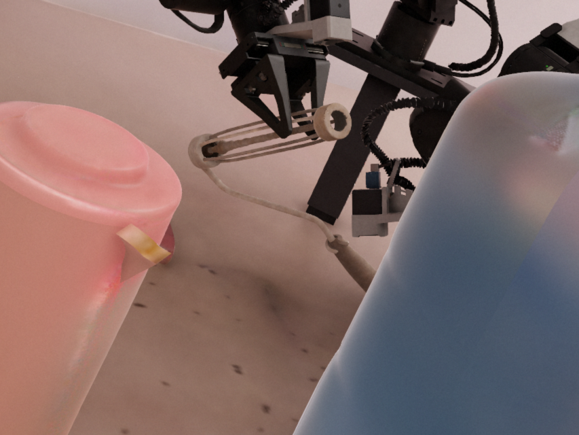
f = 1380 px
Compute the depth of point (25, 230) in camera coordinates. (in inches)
Approximately 34.8 inches
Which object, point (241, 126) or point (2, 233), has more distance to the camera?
Point (241, 126)
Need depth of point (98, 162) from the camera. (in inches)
Approximately 35.5 inches
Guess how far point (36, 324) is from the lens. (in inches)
Approximately 36.0 inches
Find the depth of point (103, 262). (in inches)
Approximately 35.6 inches
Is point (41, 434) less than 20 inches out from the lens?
No
